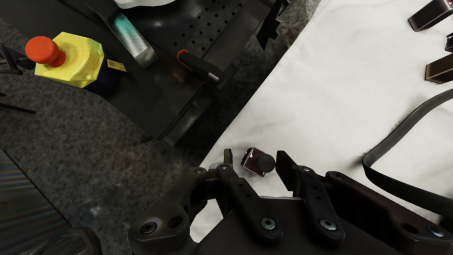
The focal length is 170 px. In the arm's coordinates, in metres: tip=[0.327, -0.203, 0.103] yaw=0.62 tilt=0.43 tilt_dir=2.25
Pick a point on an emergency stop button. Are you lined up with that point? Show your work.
Emergency stop button: at (69, 59)
Going straight down, the gripper lands at: (250, 157)
Error right in the picture ≈ -0.286 m
Error up in the picture ≈ 0.144 m
Picture right, in the arm's axes = (cos(yaw), sin(yaw)) = (cos(0.62), sin(0.62)) = (0.814, 0.581)
Picture up, in the arm's axes = (-sin(yaw), cos(yaw)) = (-0.581, 0.814)
Move = error right × picture right + error up × picture up = -0.286 × (0.814, 0.581) + 0.144 × (-0.581, 0.814) = (-0.316, -0.049) m
Target = tip + move = (0.327, -0.203) + (-0.316, -0.049) = (0.011, -0.252) m
Length of the move = √((-0.316)² + (-0.049)²) = 0.320 m
Lined up (within 0.02 m)? 0.320 ≥ 0.02, so no
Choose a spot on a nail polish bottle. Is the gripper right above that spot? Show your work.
Nail polish bottle: at (430, 15)
Going straight down, the gripper lands at: (250, 157)
Error right in the picture ≈ 0.263 m
Error up in the picture ≈ 0.214 m
Picture right, in the arm's axes = (cos(yaw), sin(yaw)) = (cos(0.62), sin(0.62)) = (0.814, 0.581)
Picture up, in the arm's axes = (-sin(yaw), cos(yaw)) = (-0.581, 0.814)
Move = error right × picture right + error up × picture up = 0.263 × (0.814, 0.581) + 0.214 × (-0.581, 0.814) = (0.090, 0.327) m
Target = tip + move = (0.327, -0.203) + (0.090, 0.327) = (0.417, 0.124) m
Length of the move = √(0.090² + 0.327²) = 0.339 m
Lined up (within 0.02 m)? 0.339 ≥ 0.02, so no
